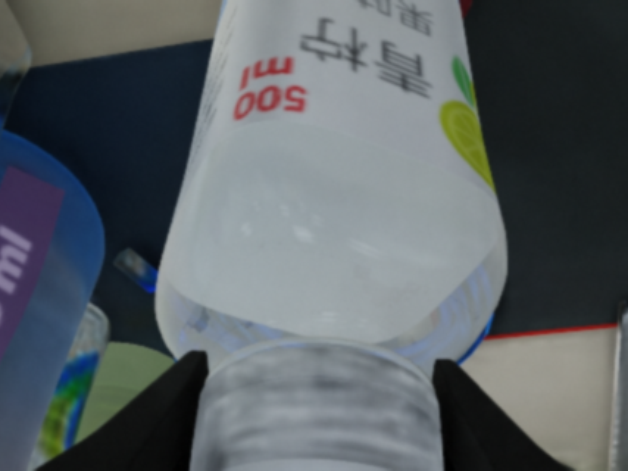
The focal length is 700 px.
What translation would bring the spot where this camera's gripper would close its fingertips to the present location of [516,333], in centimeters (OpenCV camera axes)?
(10.8, 2.7, 25.5)

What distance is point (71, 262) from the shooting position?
0.28 meters

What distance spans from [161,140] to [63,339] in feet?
0.29

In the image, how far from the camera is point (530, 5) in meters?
0.24

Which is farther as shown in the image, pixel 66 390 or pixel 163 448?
pixel 66 390

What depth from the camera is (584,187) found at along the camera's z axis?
0.30 meters

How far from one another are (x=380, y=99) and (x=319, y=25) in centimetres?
2.1

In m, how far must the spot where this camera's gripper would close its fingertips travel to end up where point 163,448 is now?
0.04

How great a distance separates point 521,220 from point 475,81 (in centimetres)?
7.9

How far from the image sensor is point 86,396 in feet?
1.16

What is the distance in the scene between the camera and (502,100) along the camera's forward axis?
0.27 m

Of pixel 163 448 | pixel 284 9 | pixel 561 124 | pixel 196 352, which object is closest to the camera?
pixel 163 448

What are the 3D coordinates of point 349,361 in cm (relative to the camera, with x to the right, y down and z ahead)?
(0.5, 1.8, 9.9)

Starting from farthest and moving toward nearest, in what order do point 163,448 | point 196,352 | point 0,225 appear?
point 0,225 → point 196,352 → point 163,448

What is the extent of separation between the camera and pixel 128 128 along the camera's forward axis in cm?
28.8

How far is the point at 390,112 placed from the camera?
0.12 meters

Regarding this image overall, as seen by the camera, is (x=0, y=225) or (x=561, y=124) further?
(x=561, y=124)

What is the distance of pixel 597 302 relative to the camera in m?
0.35

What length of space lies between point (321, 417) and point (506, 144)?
215 millimetres

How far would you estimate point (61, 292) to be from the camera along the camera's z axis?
27.4 centimetres

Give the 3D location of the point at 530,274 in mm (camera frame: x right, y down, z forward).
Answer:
(106, 19, 340)

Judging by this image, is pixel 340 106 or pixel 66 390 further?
pixel 66 390

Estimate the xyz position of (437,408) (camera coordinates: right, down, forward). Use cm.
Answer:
(1.9, 2.7, 10.8)

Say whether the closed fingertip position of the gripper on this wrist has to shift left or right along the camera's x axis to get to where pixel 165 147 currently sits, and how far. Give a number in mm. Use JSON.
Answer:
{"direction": "left", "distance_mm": 64}

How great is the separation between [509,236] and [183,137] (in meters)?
0.15

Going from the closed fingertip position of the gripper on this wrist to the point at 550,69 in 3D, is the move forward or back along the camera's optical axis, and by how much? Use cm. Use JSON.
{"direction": "forward", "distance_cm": 13.8}

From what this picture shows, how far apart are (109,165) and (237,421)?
22.8 cm
